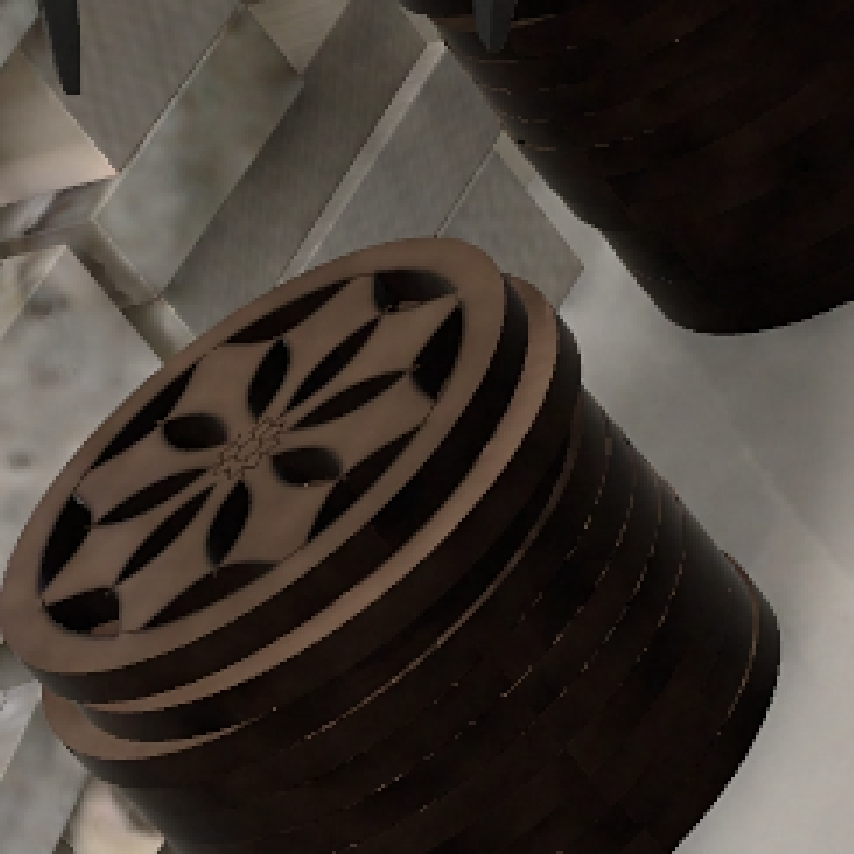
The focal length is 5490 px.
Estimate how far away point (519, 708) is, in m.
1.163
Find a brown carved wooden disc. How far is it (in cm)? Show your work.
Position in the image: (271, 393)
Edge pixels: (25, 662), (507, 276)
Size in the image = √((507 − 25)² + (662 − 276)²) = 618 px
Real size ≈ 13.4 cm
Depth = focal length × real size / size in the image = 5490 × 13.4 / 618 = 119.0 cm
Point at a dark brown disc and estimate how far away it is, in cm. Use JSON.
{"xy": [456, 768], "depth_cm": 116.1}
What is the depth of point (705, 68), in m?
1.296
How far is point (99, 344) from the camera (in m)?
1.309
